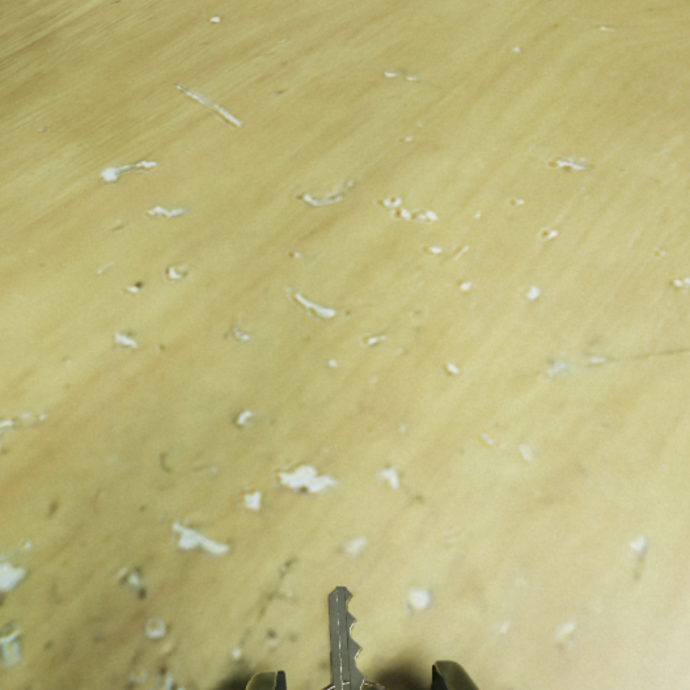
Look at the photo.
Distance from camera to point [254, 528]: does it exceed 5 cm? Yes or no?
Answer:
Yes
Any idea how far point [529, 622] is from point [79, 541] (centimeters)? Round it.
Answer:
9
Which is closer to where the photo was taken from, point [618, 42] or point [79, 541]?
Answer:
point [79, 541]
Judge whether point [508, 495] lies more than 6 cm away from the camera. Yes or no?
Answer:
Yes
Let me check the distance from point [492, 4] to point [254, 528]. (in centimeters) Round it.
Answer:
21
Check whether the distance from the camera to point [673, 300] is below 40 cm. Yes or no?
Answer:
Yes
